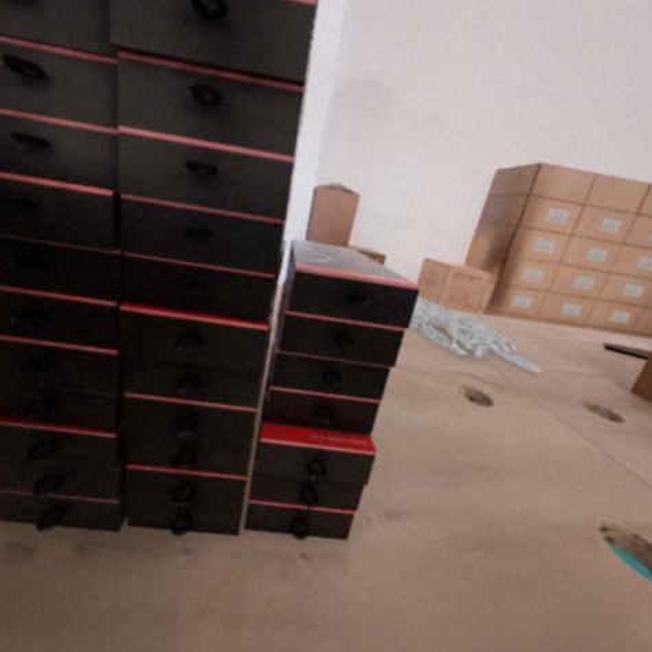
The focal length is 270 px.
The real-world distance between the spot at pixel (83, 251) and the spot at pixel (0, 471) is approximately 0.155 m.
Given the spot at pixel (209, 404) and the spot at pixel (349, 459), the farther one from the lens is the spot at pixel (349, 459).
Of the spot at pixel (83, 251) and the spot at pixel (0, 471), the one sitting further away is the spot at pixel (0, 471).
